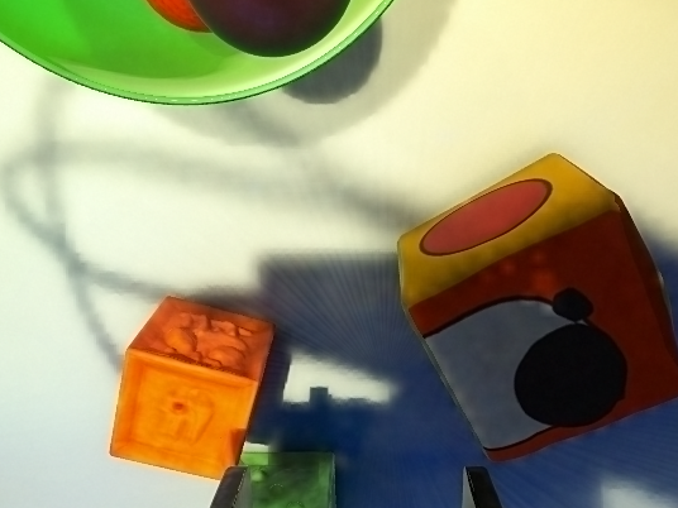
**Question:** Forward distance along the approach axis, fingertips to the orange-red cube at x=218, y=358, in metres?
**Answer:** 0.063 metres.

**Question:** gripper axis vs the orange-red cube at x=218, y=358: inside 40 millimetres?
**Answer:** No.

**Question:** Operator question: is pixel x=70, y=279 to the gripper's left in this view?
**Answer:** Yes.

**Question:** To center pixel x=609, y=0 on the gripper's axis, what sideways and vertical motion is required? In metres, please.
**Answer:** Right: 0.099 metres, up: 0.160 metres.

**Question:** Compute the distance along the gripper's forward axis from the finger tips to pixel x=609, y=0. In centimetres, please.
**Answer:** 8.4 centimetres.

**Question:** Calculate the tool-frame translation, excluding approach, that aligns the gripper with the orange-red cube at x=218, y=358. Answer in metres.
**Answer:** Left: 0.058 metres, up: 0.018 metres.

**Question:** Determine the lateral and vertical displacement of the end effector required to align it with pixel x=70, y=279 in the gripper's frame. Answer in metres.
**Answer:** Left: 0.135 metres, up: 0.043 metres.

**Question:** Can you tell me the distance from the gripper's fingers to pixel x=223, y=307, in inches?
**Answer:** 4.9 inches.

